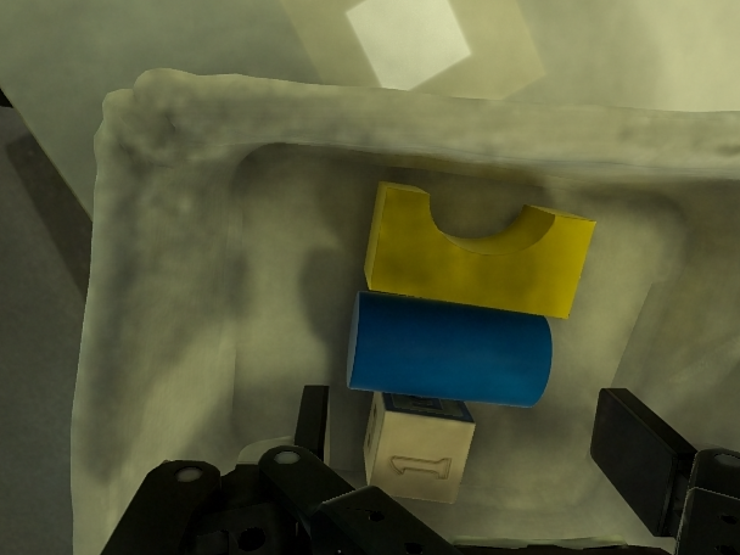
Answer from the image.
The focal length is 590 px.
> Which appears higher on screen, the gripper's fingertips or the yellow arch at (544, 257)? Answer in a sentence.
The yellow arch at (544, 257) is higher in the frame.
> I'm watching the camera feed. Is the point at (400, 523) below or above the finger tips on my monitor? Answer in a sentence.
In the photo, the point at (400, 523) is below the finger tips.
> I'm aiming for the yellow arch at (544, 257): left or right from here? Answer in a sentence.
I'm going with right.
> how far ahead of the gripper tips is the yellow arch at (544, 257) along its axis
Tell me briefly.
The yellow arch at (544, 257): 0.9 cm.
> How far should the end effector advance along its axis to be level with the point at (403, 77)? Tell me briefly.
About 4.5 cm.
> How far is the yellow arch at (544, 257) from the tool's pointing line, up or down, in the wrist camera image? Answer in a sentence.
Moving 4.3 cm up aligns it.
